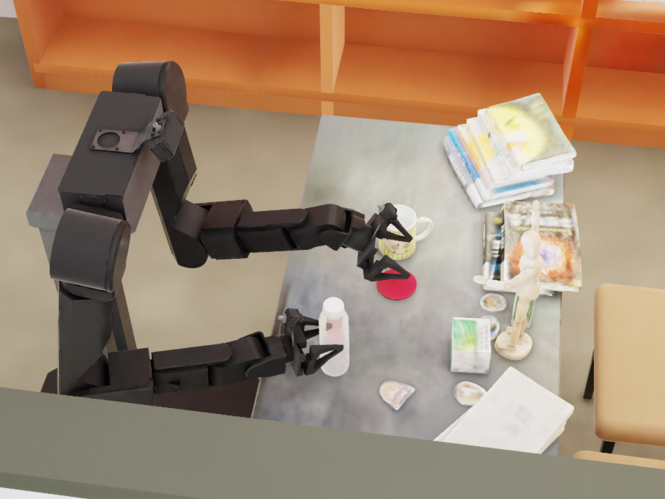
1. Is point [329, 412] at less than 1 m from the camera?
No.
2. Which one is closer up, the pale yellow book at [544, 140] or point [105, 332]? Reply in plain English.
Point [105, 332] is nearer.
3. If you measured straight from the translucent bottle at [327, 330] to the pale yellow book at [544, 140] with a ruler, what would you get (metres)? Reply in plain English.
I'd say 0.77 m.
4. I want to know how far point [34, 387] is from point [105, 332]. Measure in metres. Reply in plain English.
Around 1.34 m, point to point.
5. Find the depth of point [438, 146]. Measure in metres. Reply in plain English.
Roughly 2.84 m.
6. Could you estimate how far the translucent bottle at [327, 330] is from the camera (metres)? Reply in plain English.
Roughly 2.25 m.
